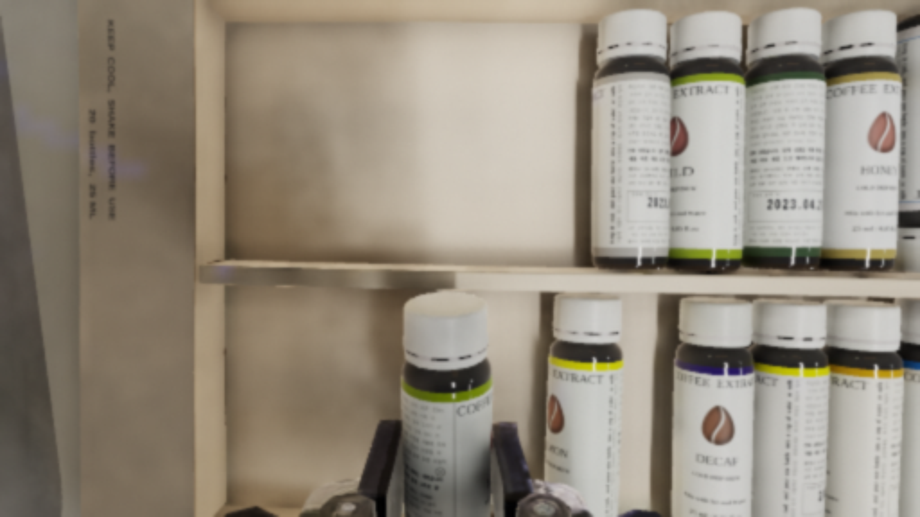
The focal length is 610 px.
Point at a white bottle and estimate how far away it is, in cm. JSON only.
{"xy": [433, 419], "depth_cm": 14.9}
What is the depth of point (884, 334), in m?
0.184
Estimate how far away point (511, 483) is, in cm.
14.0
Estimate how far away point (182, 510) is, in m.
0.188
